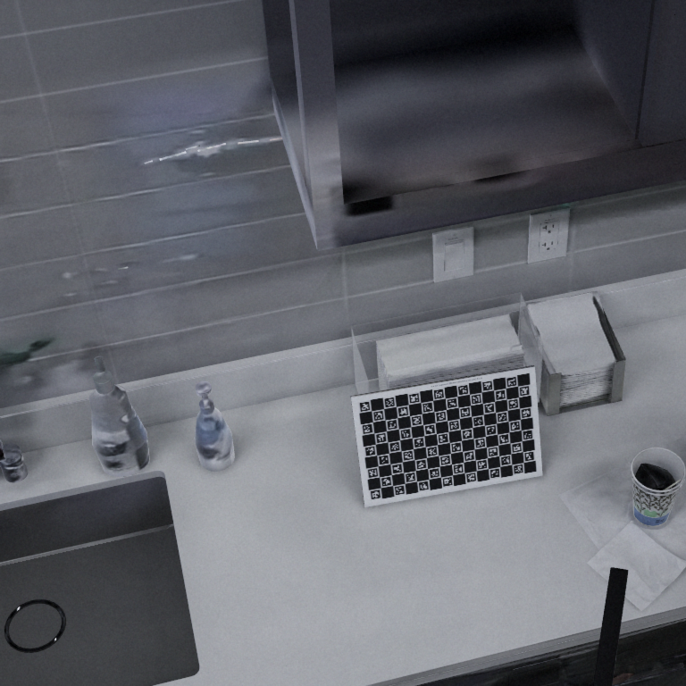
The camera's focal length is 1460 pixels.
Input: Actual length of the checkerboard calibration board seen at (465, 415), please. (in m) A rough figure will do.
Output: 0.3 m
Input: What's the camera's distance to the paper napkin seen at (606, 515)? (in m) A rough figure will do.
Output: 2.4 m
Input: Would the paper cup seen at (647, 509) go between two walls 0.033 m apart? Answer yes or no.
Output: no
